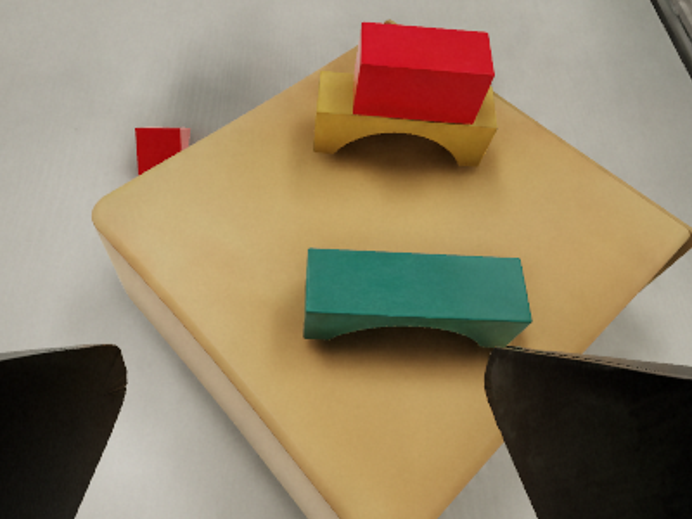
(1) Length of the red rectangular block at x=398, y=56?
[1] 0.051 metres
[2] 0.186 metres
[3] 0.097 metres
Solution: 1
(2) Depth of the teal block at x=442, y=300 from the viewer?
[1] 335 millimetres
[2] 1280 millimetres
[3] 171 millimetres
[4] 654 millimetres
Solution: 3
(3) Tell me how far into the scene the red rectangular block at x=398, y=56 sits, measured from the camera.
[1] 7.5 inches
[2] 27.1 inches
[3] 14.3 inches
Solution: 1
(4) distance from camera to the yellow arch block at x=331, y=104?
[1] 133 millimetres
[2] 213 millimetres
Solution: 2
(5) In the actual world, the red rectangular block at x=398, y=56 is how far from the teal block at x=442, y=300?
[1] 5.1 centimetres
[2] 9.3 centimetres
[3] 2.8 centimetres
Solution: 2
